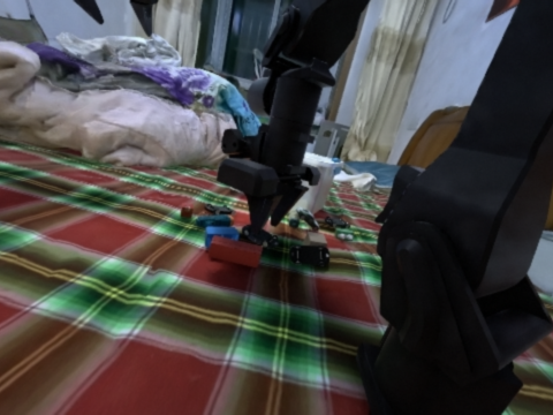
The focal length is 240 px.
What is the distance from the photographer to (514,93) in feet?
0.384

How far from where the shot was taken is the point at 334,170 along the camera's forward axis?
0.528m

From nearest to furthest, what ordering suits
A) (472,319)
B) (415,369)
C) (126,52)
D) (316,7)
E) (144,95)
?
1. (472,319)
2. (415,369)
3. (316,7)
4. (144,95)
5. (126,52)

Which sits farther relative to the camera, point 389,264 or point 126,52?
point 126,52

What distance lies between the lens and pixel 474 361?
0.107m

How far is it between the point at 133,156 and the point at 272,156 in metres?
0.434

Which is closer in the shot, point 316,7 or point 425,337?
point 425,337

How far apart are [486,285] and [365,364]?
0.105 metres

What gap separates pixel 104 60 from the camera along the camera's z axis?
64.0cm

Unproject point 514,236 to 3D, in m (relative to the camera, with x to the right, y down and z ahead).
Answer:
(0.117, 0.014, 0.121)

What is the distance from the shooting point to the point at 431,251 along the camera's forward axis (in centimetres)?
12.2

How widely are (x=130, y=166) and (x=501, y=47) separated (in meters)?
0.632

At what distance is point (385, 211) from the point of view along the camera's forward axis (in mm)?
158

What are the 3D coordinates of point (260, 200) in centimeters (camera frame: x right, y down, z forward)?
(-2.1, -1.1, 31.4)

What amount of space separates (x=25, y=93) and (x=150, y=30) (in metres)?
0.344

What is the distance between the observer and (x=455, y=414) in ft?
0.422

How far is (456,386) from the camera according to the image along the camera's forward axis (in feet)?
0.405
